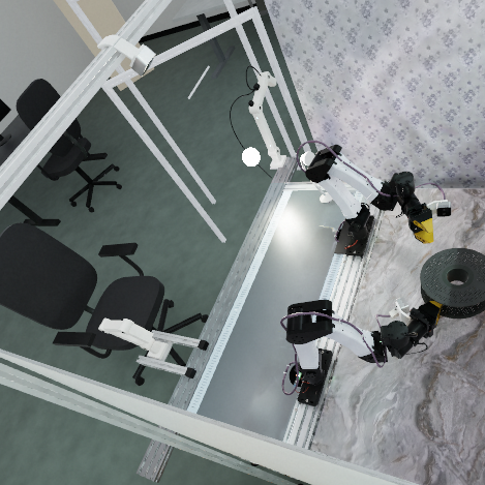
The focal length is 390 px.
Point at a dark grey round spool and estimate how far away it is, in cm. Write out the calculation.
Pixel: (453, 270)
Endpoints: (459, 248), (459, 318)
Span in pixels = 318 - 248 = 70 px
Physical span ≈ 20.5 cm
Distance from the camera = focal length · physical span / span in pixels = 390 · 20.5 / 70 = 114.2 cm
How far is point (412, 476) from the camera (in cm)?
109.0
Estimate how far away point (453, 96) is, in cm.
129.6
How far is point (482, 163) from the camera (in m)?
1.479
